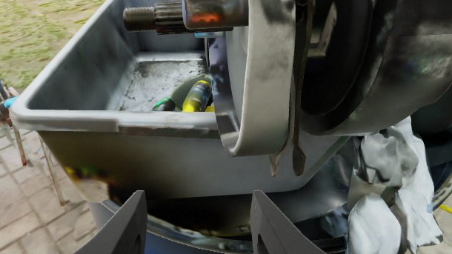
the grey metal gearbox housing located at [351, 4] offset from the gripper tips along pointing direction: 5.1 centimetres
the yellow handled screwdriver located at [200, 97] offset from the gripper tips along pointing direction: 29.7 centimetres
the grey rag located at [384, 160] offset from the gripper tips along pointing direction: 14.4 centimetres
point [211, 210] offset from the gripper tips along pointing direction: 14.3 centimetres
point [364, 166] offset from the gripper tips along pointing direction: 14.1 centimetres
left or right from the gripper to the grey metal gearbox housing: right
